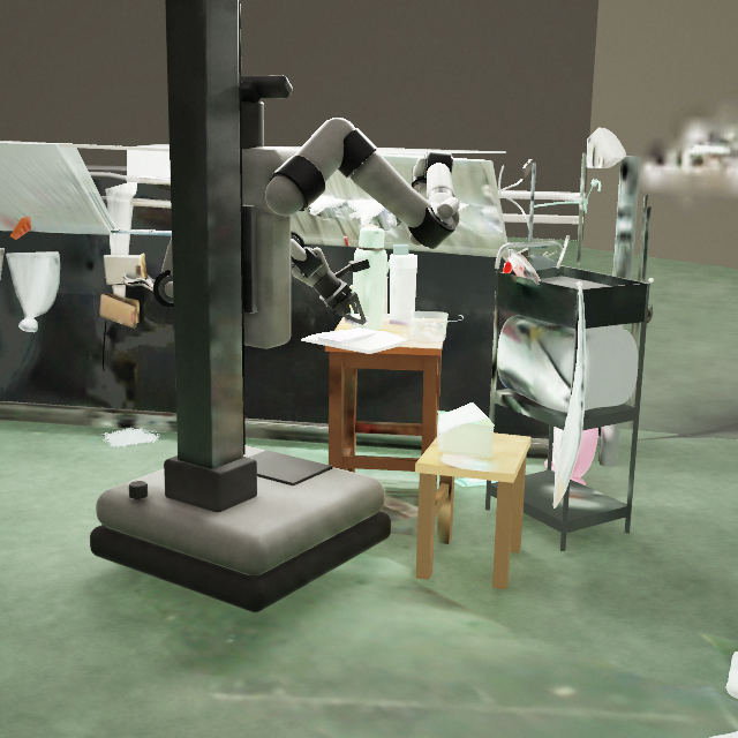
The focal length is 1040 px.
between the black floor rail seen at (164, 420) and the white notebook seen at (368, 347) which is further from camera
black floor rail

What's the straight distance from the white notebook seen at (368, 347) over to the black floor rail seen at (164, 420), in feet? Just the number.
3.6

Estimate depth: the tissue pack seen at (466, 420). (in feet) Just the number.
7.3

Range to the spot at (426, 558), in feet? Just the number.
7.5

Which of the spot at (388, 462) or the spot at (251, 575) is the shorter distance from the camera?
spot at (251, 575)

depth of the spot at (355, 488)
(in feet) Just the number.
7.5

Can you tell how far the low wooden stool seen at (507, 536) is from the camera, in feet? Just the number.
7.3

